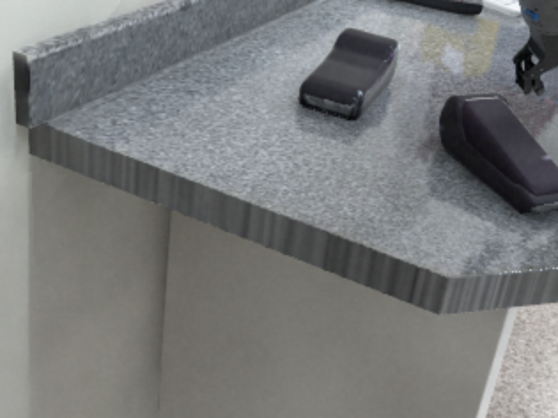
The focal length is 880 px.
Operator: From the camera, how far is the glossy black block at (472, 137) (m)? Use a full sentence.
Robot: The glossy black block at (472, 137) lies at roughly 0.891 metres from the camera.
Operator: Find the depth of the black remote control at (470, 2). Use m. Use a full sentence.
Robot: Along the camera's viewing axis, the black remote control at (470, 2) is 1.358 metres out.
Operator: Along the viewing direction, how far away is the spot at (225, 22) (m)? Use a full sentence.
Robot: Looking through the camera, the spot at (225, 22) is about 1.123 metres away.
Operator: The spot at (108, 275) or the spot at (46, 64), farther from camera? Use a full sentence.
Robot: In terms of distance to the camera, between the spot at (108, 275) and the spot at (46, 64) the larger belongs to the spot at (108, 275).
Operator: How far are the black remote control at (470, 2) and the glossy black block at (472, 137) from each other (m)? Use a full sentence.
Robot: From the black remote control at (470, 2) to the glossy black block at (472, 137) it is 0.542 metres.
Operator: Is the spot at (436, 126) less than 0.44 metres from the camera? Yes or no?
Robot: No.
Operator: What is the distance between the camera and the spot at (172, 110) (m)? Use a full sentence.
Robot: The camera sees the spot at (172, 110) at a depth of 0.940 metres.
